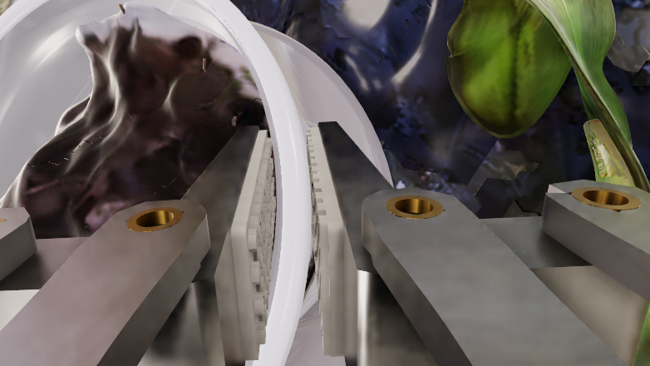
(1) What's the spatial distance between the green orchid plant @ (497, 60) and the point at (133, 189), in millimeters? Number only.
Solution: 144
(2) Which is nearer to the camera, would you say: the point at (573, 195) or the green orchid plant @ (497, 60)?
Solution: point at (573, 195)
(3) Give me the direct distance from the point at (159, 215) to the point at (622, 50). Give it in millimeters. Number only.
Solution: 219
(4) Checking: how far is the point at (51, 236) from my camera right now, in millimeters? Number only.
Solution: 125
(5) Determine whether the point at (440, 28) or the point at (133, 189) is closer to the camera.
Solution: point at (133, 189)
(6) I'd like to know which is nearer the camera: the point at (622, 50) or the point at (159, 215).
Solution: point at (159, 215)
